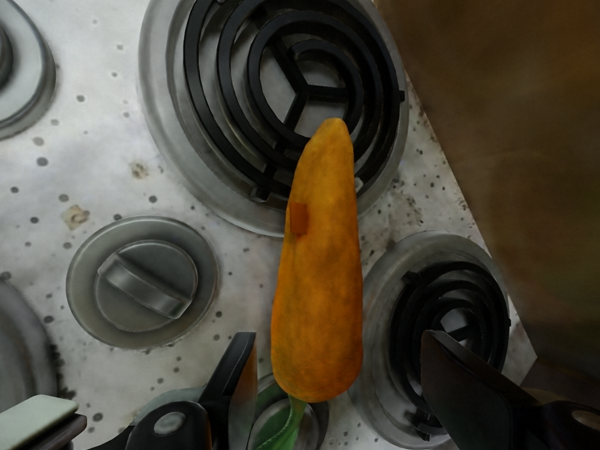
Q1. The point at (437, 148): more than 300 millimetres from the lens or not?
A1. No.

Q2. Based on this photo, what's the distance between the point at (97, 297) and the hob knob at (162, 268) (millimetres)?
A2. 22 millimetres.

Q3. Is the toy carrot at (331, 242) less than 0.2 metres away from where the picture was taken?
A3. Yes.

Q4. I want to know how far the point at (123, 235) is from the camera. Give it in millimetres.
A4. 101 millimetres.

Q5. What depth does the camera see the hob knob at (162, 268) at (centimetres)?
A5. 10.2 centimetres.

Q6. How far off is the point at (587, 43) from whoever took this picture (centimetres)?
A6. 10.4 centimetres.

